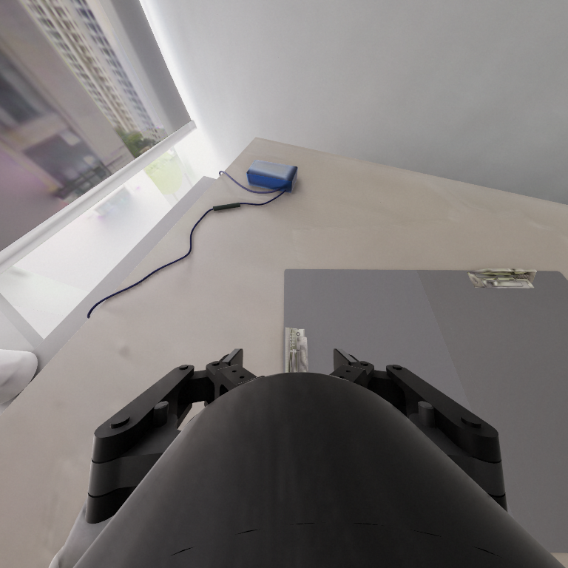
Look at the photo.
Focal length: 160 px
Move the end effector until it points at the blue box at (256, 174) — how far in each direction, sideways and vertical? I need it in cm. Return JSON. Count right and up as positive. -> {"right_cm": -7, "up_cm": 34}
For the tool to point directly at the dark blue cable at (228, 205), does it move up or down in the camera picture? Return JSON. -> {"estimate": "up"}
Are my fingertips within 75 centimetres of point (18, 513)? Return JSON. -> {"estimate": true}
